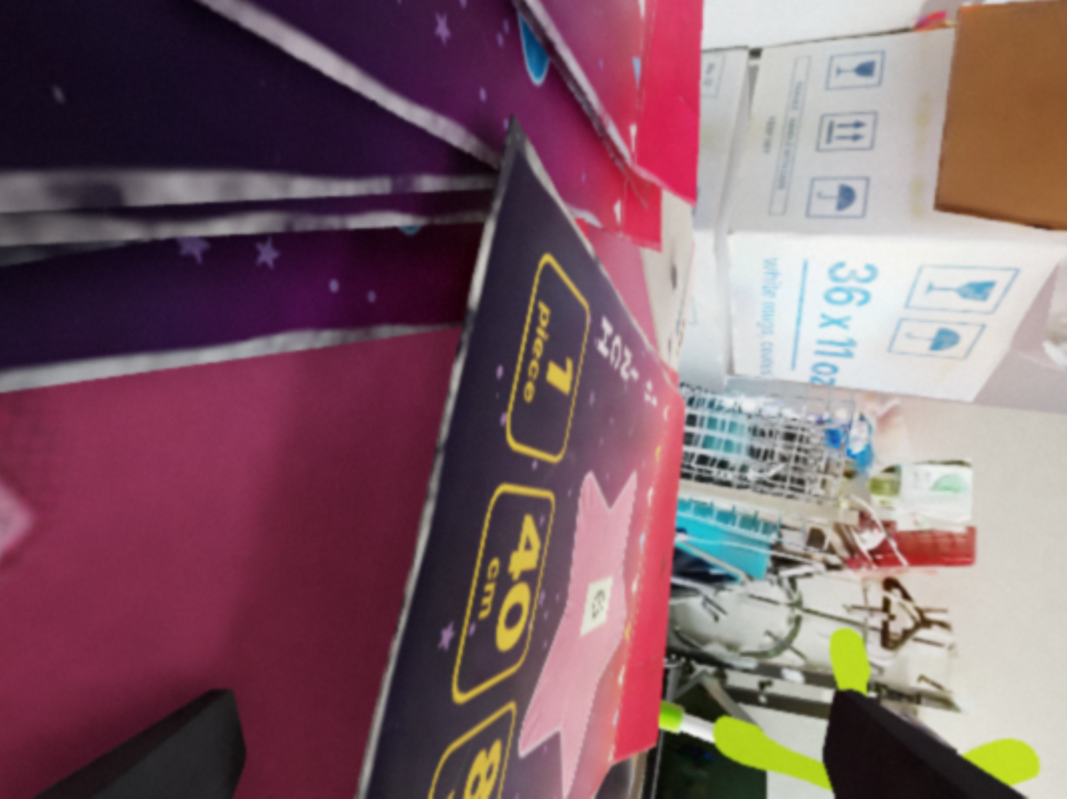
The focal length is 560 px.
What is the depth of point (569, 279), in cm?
12.4
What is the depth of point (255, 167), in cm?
6.2
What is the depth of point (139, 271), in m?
0.065
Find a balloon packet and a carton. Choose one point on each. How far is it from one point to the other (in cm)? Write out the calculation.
Balloon packet: at (483, 685), depth ≈ 10.8 cm
Carton: at (999, 181), depth ≈ 51.4 cm
Offset across the image ≈ 50.0 cm
Depth offset = 51.4 - 10.8 = 40.6 cm
Straight-line distance = √(offset across the image² + depth offset²) = √(50.0² + 40.6²) = 64.4 cm
